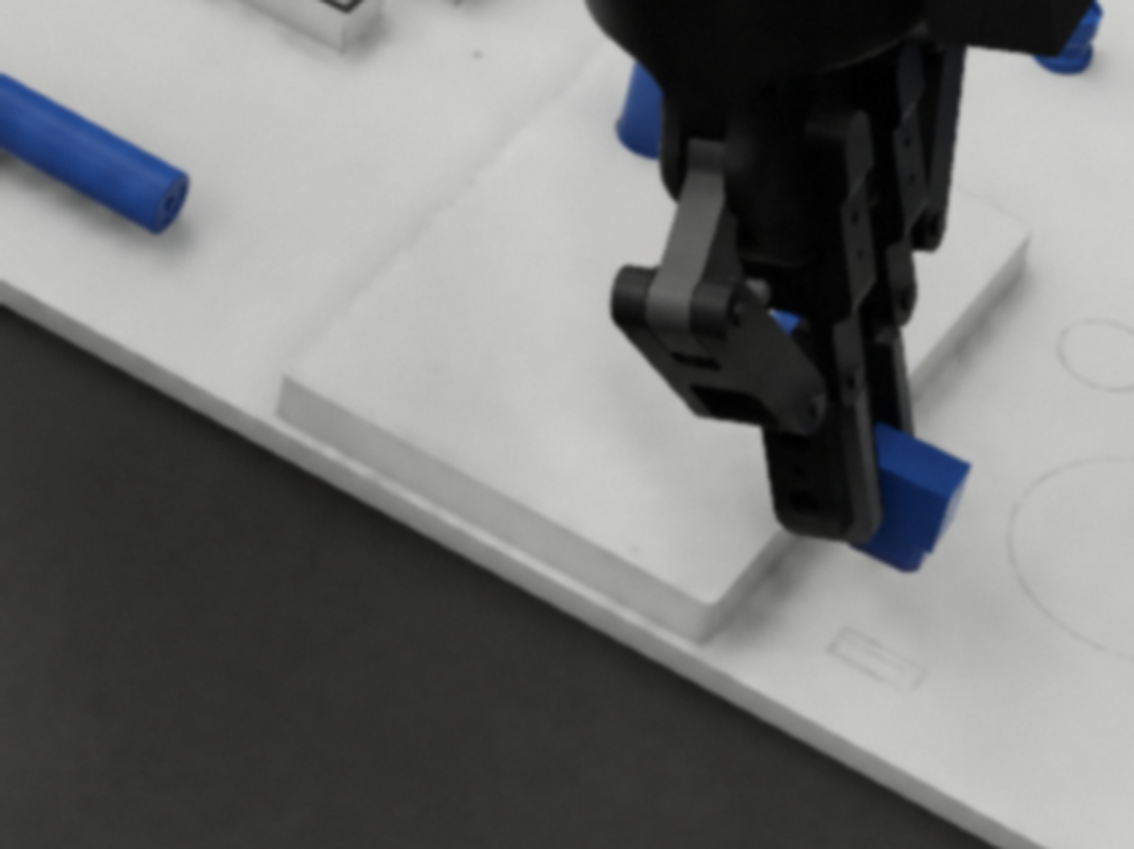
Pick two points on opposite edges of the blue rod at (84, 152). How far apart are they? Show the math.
Physical span ≈ 1.5 cm
Endpoints: (67, 185), (100, 125)
Span in the image = √((100 - 67)² + (185 - 125)²) = 68 px
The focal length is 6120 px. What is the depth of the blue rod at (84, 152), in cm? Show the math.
Depth = focal length · physical span / span in the image = 6120 · 1.5 / 68 = 135.0 cm
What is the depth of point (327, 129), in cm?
135.6
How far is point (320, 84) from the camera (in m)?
1.366
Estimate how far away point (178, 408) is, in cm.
129.4
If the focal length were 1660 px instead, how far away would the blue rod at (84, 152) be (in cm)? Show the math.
Depth = focal length · physical span / span in the image = 1660 · 1.5 / 68 = 36.6 cm
